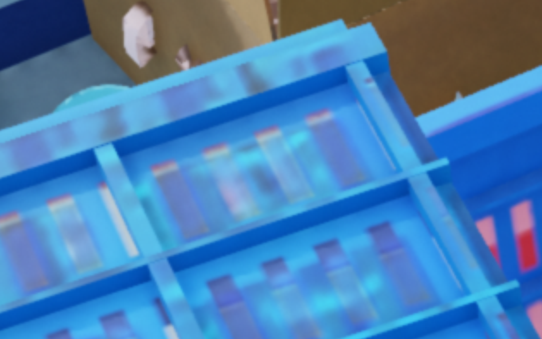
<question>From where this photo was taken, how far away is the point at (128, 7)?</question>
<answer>About 3.01 meters</answer>
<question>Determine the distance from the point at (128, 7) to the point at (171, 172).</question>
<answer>About 0.94 meters</answer>
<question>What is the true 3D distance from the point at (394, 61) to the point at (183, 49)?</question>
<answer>About 0.22 meters</answer>
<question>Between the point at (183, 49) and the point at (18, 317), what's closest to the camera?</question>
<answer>The point at (18, 317)</answer>
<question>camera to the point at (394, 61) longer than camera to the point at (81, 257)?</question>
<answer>Yes</answer>
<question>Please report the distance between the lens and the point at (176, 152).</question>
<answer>About 2.08 meters</answer>
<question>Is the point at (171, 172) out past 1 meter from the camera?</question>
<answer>Yes</answer>
